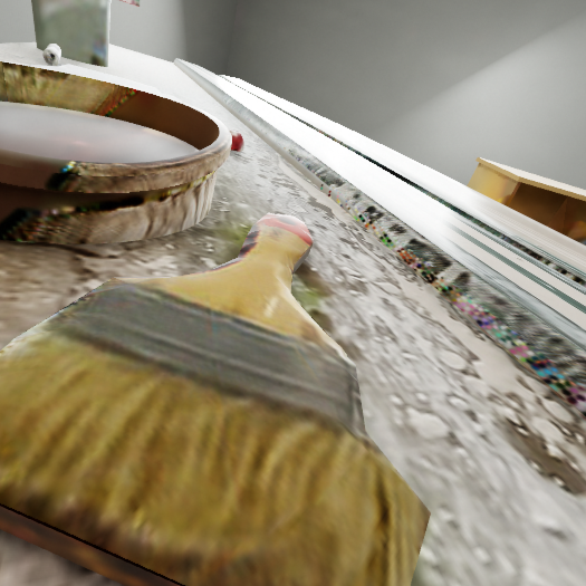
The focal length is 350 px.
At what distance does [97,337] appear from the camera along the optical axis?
3.58 inches

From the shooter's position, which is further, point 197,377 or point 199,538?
point 197,377

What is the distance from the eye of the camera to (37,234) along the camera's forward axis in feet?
0.463

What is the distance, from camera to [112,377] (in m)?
0.081

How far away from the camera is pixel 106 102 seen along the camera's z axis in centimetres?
26.8

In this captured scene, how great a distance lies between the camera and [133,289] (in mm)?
114

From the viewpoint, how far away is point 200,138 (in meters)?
0.254

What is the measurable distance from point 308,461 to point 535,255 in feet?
1.222

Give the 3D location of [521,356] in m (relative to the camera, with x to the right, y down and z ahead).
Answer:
(0.113, 0.033, 0.182)

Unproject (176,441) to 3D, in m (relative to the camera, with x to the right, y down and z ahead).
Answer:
(-0.025, 0.032, 0.071)

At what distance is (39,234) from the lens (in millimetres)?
142

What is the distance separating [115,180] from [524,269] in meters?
0.269

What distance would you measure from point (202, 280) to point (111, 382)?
0.195 ft

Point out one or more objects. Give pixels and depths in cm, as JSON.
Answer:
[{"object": "yellow paint brush", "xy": [252, 480], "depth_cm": 6.9}]

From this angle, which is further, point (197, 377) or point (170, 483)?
point (197, 377)

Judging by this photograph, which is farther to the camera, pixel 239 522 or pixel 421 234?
pixel 421 234

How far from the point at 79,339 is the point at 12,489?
3.9 cm

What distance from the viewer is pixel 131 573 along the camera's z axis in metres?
0.055
